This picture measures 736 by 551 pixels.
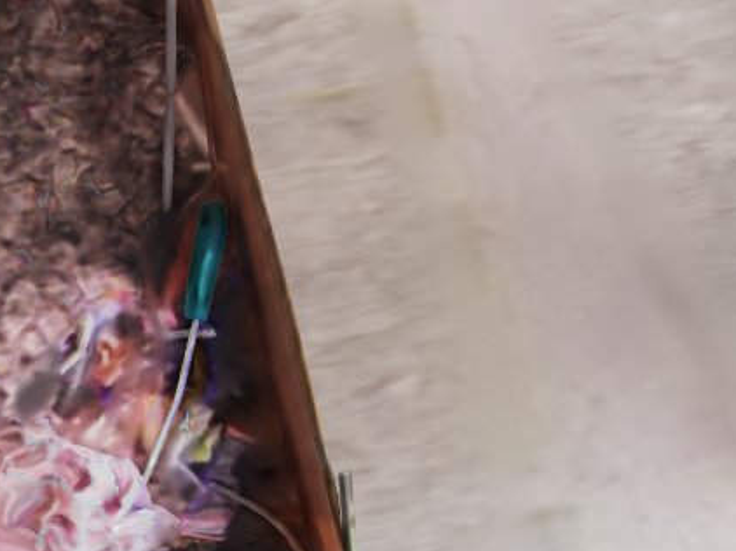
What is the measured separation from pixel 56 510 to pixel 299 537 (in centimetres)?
20.8

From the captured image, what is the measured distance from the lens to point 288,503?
1.258 m

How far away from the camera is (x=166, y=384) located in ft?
4.147

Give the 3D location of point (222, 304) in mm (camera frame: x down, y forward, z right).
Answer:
(23, 1259, -115)

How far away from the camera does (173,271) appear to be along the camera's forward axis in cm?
126.9

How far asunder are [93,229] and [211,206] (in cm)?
11.1

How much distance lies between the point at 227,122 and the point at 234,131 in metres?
0.025

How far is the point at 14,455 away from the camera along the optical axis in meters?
1.168

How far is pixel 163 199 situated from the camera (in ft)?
4.203

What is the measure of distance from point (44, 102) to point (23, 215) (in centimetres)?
9.7

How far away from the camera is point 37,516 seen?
45.83 inches

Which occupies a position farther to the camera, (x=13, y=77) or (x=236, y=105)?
(x=13, y=77)

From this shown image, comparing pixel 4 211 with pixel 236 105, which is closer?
pixel 236 105

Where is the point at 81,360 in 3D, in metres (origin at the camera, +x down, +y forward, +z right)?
(0.067, 1.258, -0.227)

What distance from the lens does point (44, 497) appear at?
1.178m

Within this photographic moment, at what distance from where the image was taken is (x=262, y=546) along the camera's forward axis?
4.133 feet

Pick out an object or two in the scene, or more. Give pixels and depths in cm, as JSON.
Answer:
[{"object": "pink rag", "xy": [35, 544], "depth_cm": 117.4}]
